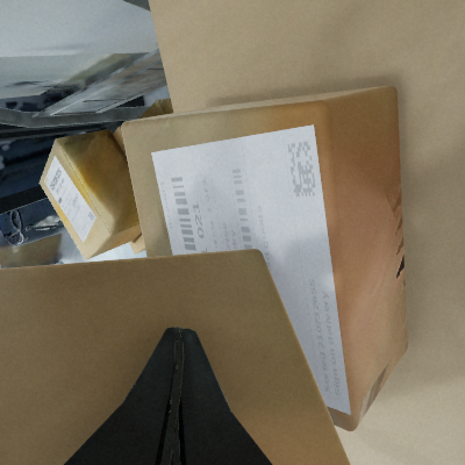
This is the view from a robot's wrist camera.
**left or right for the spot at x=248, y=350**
right

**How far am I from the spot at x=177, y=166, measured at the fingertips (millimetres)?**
79

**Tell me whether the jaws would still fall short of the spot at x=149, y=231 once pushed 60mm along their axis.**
Yes.

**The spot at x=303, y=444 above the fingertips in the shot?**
No.

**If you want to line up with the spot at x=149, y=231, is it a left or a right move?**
left

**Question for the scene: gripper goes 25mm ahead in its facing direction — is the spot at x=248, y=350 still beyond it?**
No.

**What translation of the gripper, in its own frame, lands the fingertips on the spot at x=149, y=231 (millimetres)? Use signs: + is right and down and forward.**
-16, 15, 89

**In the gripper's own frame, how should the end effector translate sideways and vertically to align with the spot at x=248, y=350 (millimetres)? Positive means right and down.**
20, 11

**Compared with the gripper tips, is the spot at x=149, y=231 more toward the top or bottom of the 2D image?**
Top.

